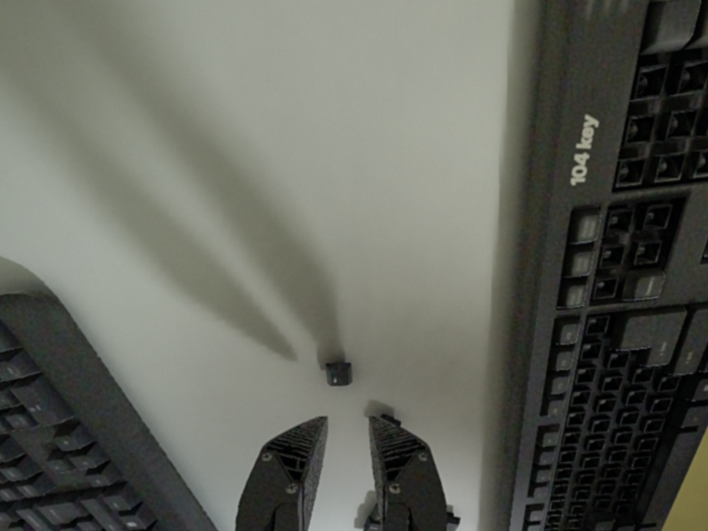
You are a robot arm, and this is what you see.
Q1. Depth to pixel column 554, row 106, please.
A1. 0.130 metres

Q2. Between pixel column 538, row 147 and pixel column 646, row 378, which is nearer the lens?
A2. Pixel column 538, row 147

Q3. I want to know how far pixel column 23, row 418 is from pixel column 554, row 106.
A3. 0.351 metres

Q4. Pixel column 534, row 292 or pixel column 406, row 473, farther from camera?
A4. Pixel column 534, row 292

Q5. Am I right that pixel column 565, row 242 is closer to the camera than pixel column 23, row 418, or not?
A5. Yes

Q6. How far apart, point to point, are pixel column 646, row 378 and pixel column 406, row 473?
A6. 0.182 metres

